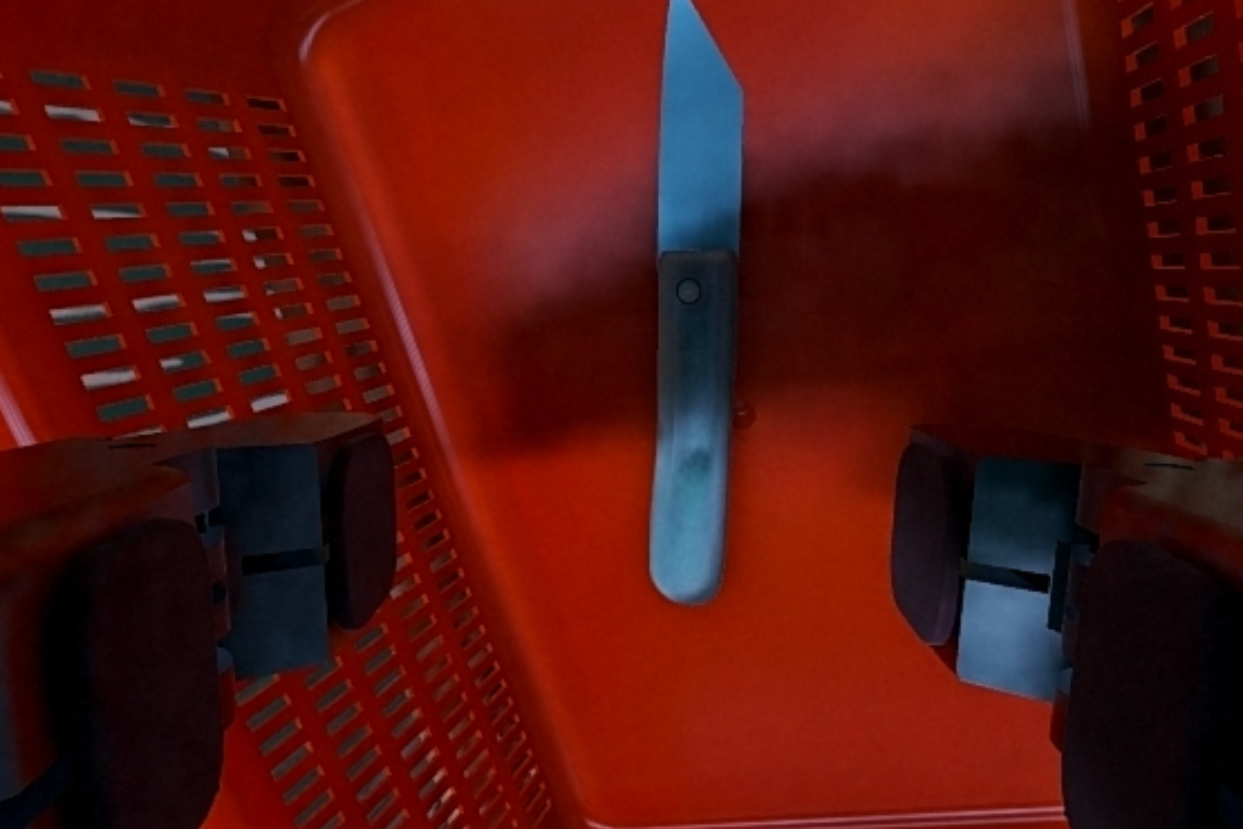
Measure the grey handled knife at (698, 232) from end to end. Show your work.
True size ~ 15.0 cm
Edges: (686, 604), (705, 25)
Size in pixels = sqrt((705 - 686)**2 + (604 - 25)**2) = 579 px
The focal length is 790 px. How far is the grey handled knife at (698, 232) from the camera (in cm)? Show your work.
Distance = focal length * true size / size in pixels = 790 * 15.0 / 579 = 20.5 cm
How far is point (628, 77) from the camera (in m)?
0.198
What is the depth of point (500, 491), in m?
0.247
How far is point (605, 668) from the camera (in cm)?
25.8
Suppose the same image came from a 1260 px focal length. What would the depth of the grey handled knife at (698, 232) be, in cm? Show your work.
Distance = focal length * true size / size in pixels = 1260 * 15.0 / 579 = 32.6 cm
